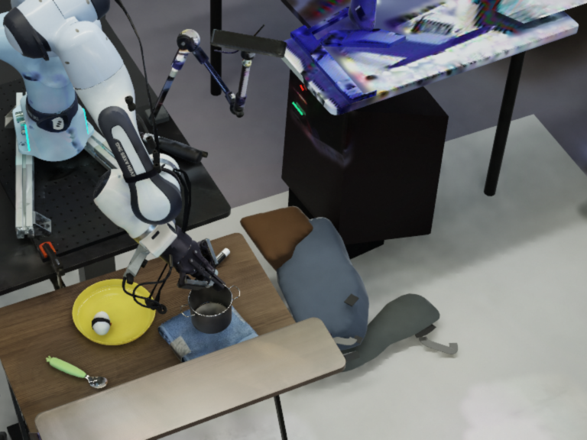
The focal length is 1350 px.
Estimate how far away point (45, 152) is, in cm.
319.1
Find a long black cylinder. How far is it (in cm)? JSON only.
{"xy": [179, 148], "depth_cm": 328.0}
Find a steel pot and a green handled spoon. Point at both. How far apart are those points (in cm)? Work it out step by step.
Steel pot: pixel (209, 313), depth ~ 293.8 cm
Green handled spoon: pixel (56, 361), depth ~ 289.3 cm
Difference across the image ~ 33.9 cm
Depth difference = 293.8 - 289.3 = 4.5 cm
Total distance = sqrt(difference across the image**2 + depth difference**2) = sqrt(33.9**2 + 4.5**2) = 34.2 cm
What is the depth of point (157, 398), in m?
2.70
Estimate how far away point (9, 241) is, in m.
3.11
